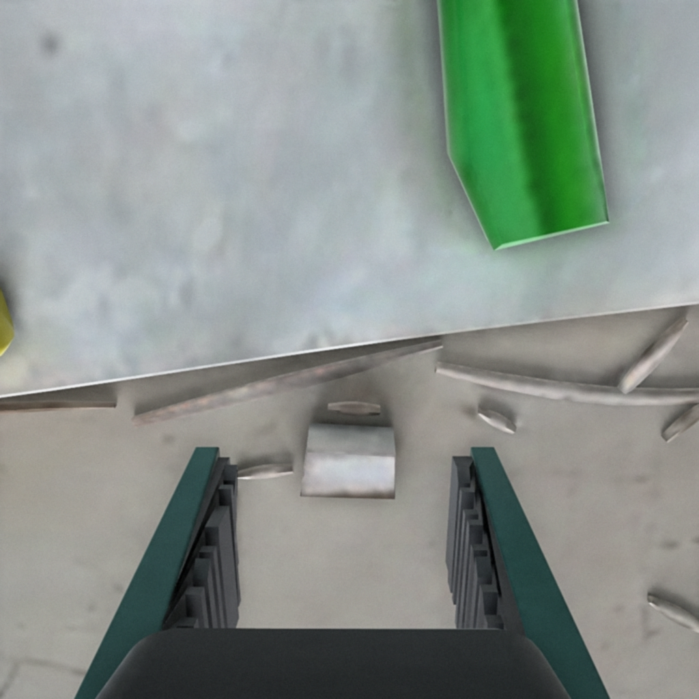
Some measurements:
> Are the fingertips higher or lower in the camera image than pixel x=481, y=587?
higher
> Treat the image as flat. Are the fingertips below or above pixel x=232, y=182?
below
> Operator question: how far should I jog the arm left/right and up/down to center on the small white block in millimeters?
3 mm right and 1 mm up
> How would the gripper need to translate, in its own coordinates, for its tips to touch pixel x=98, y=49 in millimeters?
35 mm left, 75 mm up and 6 mm forward
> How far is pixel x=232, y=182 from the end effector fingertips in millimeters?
59 mm
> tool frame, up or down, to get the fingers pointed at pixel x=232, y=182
up
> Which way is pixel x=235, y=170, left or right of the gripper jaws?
left
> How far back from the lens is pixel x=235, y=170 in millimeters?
107 mm
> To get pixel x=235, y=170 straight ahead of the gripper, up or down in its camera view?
up
